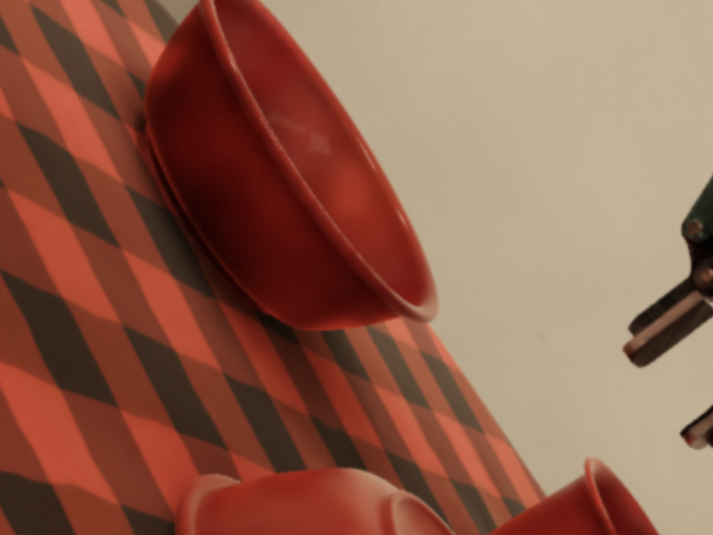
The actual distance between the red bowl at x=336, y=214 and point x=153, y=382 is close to 0.26 metres.
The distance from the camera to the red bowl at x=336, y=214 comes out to 1.06 metres.
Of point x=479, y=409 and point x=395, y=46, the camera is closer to point x=479, y=409.
